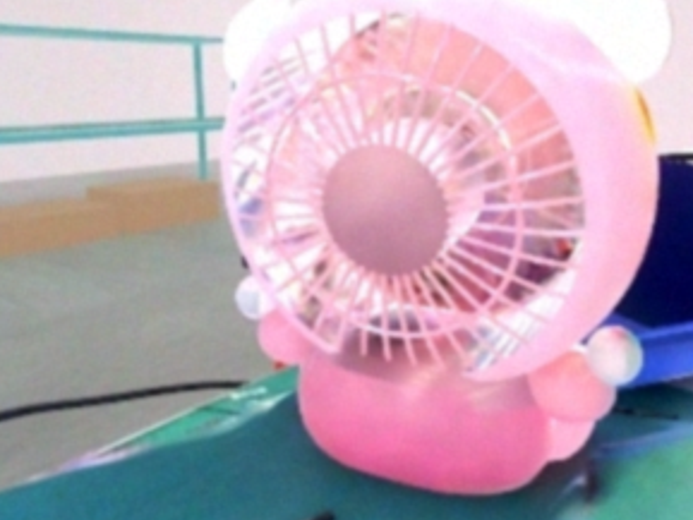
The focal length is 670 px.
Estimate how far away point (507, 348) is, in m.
0.331
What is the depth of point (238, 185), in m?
0.368
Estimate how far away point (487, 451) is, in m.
0.328
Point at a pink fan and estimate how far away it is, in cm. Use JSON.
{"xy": [463, 262], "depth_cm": 39.8}
